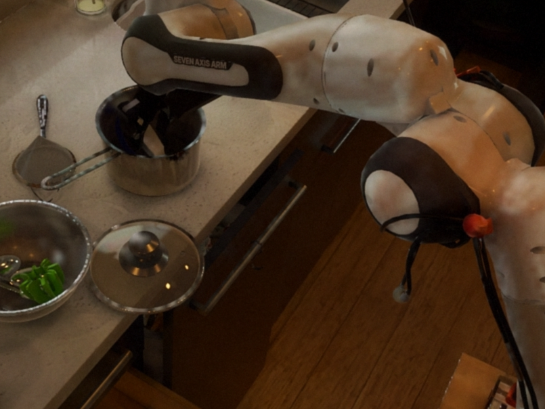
The segment joining the glass pot lid located at <147, 256> and the point at <540, 191> has a length of 601 millimeters.
In camera coordinates, the glass pot lid located at <147, 256> has a depth of 1117 millimeters.
The estimated depth of the point at <436, 132> from the camera is 737 millimeters.
From where the picture was taken, the point at <358, 227> is about 2466 millimeters away.
